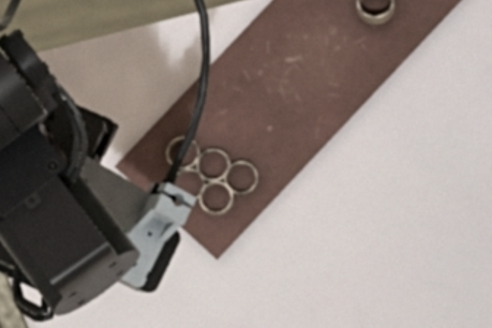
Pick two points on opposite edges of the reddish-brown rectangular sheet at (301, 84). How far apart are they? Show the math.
True size ≈ 9.9 cm
Opposite edges: (243, 29), (344, 124)
Size in pixels = √((344 - 243)² + (124 - 29)²) = 139 px
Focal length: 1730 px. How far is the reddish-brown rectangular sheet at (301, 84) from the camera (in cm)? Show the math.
Distance = focal length · true size / size in pixels = 1730 · 9.9 / 139 = 123.2 cm
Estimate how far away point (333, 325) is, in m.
1.160
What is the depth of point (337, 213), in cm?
117.8
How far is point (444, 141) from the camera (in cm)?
117.3
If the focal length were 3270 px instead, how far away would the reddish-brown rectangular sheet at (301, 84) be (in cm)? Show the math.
Distance = focal length · true size / size in pixels = 3270 · 9.9 / 139 = 232.9 cm
